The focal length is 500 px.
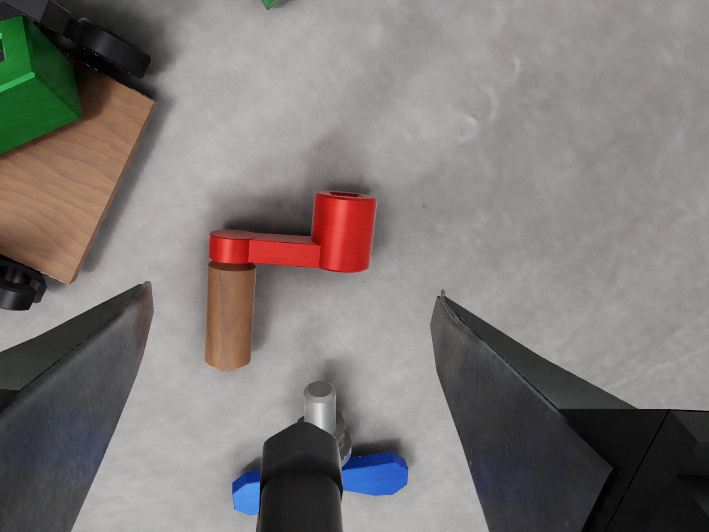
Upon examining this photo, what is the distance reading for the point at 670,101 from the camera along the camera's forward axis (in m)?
0.205

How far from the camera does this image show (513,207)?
202 millimetres

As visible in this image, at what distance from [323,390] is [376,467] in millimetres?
46

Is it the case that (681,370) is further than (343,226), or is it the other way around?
(681,370)

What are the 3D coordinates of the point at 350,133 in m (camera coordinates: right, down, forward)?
(-0.002, -0.048, 0.180)

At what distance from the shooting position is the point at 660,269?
0.224 m

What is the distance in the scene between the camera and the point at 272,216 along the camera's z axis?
0.181 meters

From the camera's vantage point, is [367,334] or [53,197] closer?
[53,197]

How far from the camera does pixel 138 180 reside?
16.8 cm

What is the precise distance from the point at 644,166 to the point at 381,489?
17.0cm

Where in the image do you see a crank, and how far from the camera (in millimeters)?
(336,250), 167 millimeters

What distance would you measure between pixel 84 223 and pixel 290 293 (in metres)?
0.076

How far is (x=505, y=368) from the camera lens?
0.331ft

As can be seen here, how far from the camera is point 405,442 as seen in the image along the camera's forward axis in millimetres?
219

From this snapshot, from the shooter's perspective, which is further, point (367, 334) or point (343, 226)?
point (367, 334)

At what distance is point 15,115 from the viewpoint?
12.9cm

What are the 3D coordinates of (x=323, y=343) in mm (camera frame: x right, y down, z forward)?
(-13, 31, 199)

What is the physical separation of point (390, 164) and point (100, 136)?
0.100 meters
